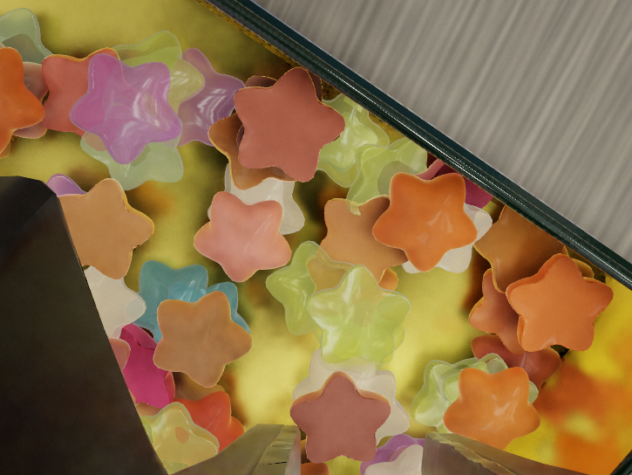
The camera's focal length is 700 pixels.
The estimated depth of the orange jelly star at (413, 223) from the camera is 13.1 cm.
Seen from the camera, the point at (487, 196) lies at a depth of 14.3 cm.
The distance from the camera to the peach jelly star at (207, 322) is 13.7 cm.
